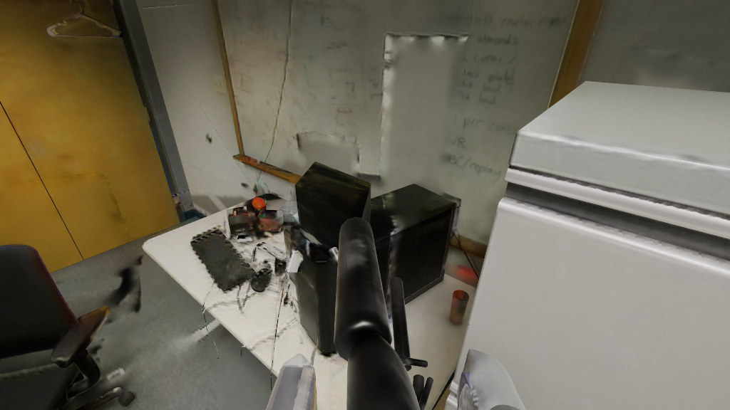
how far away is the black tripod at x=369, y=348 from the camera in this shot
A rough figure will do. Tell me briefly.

I'd say 0.08 m.

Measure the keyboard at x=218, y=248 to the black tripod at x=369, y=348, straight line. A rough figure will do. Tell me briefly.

1.60 m

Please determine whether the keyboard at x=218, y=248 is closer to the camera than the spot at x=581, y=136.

No

